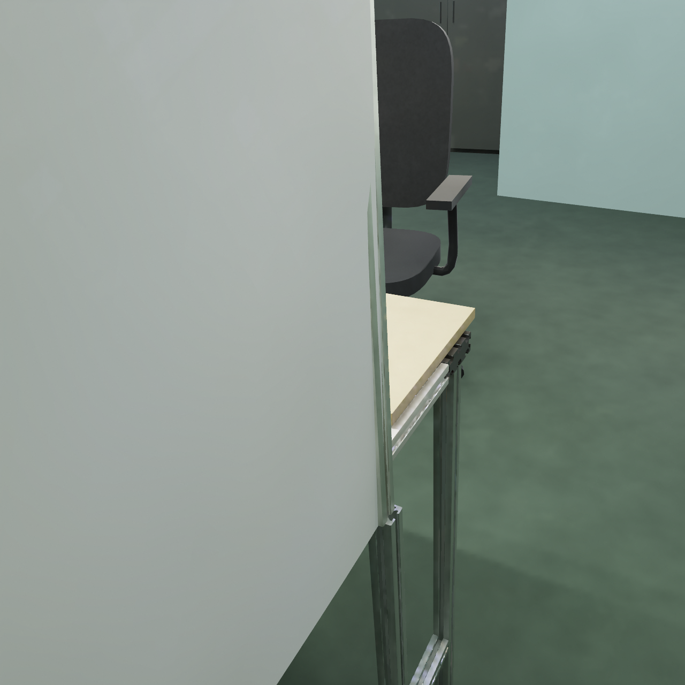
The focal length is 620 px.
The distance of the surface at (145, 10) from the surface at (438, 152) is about 178.4 cm.
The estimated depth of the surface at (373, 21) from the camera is 44.4 cm.
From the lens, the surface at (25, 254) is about 24.1 cm away.
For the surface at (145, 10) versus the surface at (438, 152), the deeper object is the surface at (438, 152).
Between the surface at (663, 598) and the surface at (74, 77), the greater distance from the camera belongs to the surface at (663, 598).
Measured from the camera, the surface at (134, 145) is 27.6 cm away.
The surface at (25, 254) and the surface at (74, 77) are 7.2 cm apart.
